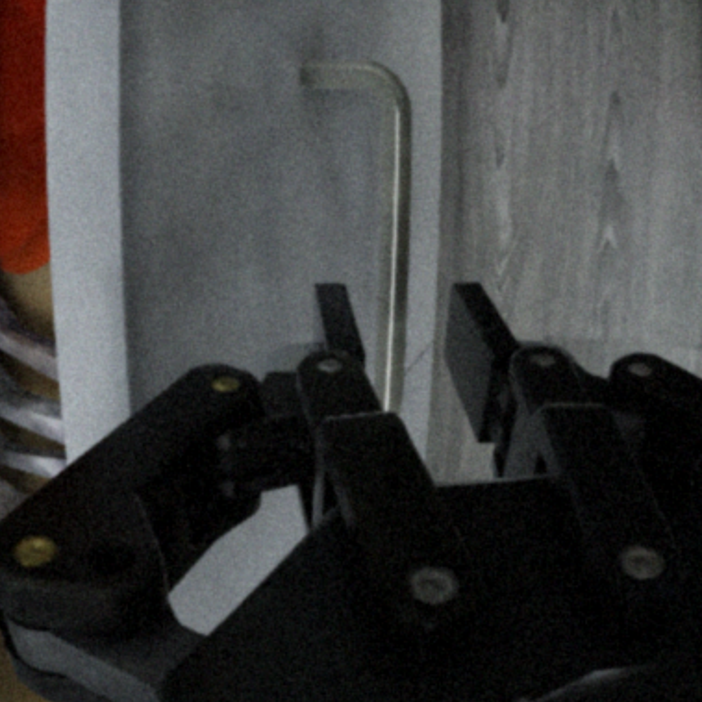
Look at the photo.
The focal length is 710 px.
How far away does pixel (x=510, y=297) sit from the point where this was shot?
A. 91.9 cm
B. 52.2 cm
-> A.
Roughly how much farther back than pixel (x=543, y=699) is pixel (x=80, y=530)?
A. 9.6 cm
B. 3.7 cm
C. 6.0 cm
-> B.
Tell me the distance from the viewpoint to pixel (x=521, y=495).
A. 6.8 cm
B. 10.0 cm
C. 4.7 cm
D. 3.2 cm
-> B.
